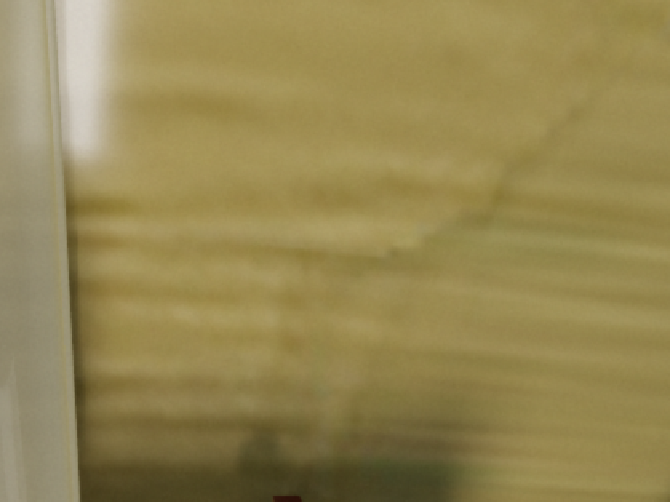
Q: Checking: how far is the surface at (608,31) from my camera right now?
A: around 0.11 meters
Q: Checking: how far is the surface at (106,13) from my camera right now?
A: around 0.09 meters
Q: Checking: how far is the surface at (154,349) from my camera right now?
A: around 0.10 meters
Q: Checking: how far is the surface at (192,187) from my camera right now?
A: around 0.10 meters
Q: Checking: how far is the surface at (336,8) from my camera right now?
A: around 0.10 meters
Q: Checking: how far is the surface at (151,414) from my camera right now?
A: around 0.10 meters
